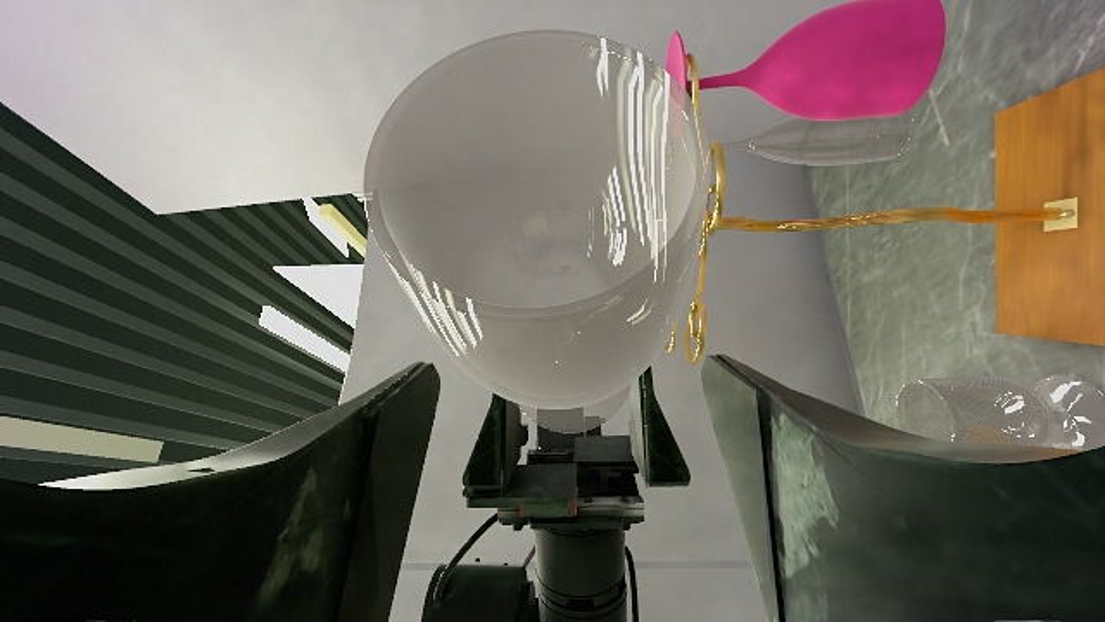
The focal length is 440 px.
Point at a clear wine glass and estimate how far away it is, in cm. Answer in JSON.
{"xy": [574, 201], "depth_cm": 14.7}
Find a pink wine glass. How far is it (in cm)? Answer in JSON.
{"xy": [833, 64], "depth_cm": 30.2}
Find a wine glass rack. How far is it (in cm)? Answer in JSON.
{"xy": [1055, 254], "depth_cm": 37.1}
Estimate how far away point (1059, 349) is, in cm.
38.9
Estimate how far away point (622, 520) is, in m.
0.236
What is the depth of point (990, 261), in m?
0.452
